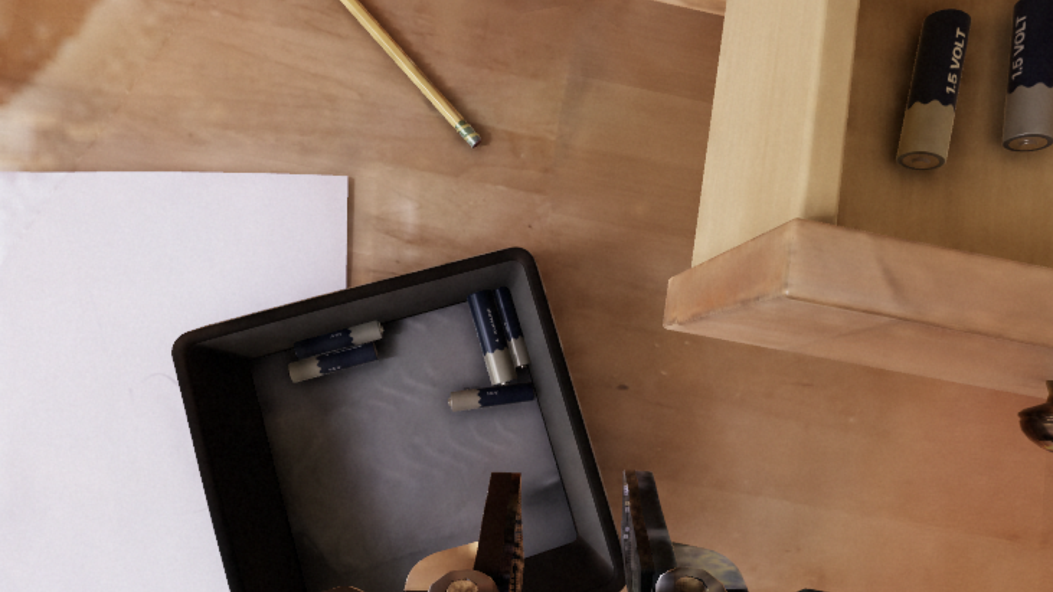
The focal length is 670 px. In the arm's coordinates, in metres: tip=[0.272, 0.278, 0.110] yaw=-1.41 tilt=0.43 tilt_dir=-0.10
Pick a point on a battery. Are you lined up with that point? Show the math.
Battery: pixel (1027, 45)
Where the gripper would land: (517, 443)
Offset right in the image ≈ 0.153 m
Offset up in the image ≈ 0.137 m
Image right, in the arm's axes = (cos(yaw), sin(yaw)) = (cos(-1.41), sin(-1.41)) = (0.160, -0.987)
Image up, in the arm's axes = (-sin(yaw), cos(yaw)) = (0.987, 0.160)
Move = offset right · image right + offset up · image up = 0.153 · (0.160, -0.987) + 0.137 · (0.987, 0.160) = (0.160, -0.129) m
New position = tip + move = (0.272, 0.278) + (0.160, -0.129) = (0.432, 0.149) m
Length of the move = √(0.160² + (-0.129)²) = 0.206 m
Lined up (within 0.02 m)? 0.206 ≥ 0.02, so no
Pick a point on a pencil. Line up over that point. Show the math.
Pencil: pixel (383, 41)
Where the gripper would land: (517, 443)
Offset right in the image ≈ -0.075 m
Offset up in the image ≈ 0.220 m
Image right, in the arm's axes = (cos(yaw), sin(yaw)) = (cos(-1.41), sin(-1.41)) = (0.160, -0.987)
Image up, in the arm's axes = (-sin(yaw), cos(yaw)) = (0.987, 0.160)
Move = offset right · image right + offset up · image up = -0.075 · (0.160, -0.987) + 0.220 · (0.987, 0.160) = (0.205, 0.109) m
New position = tip + move = (0.272, 0.278) + (0.205, 0.109) = (0.477, 0.387) m
Length of the move = √(0.205² + 0.109²) = 0.232 m
Lined up to begin with (within 0.02 m)? 0.232 ≥ 0.02, so no
